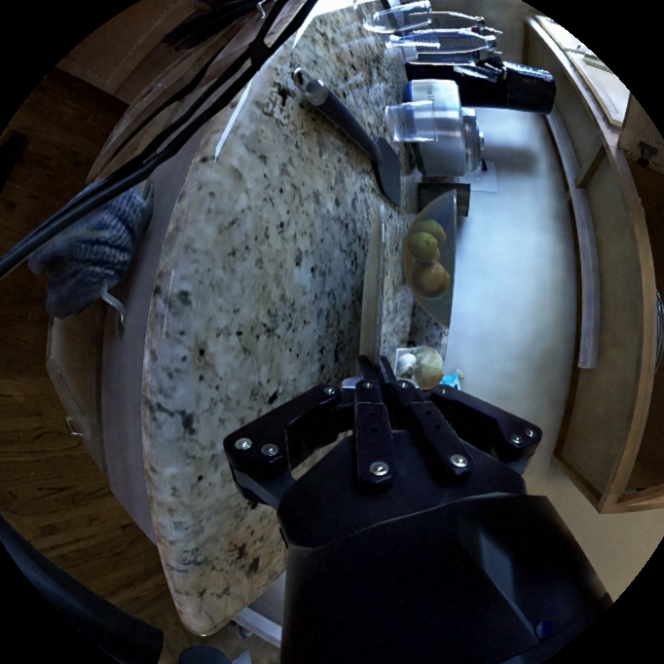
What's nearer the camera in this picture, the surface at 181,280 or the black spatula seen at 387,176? the surface at 181,280
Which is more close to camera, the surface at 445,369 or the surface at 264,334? the surface at 264,334
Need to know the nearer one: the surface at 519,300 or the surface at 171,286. the surface at 171,286
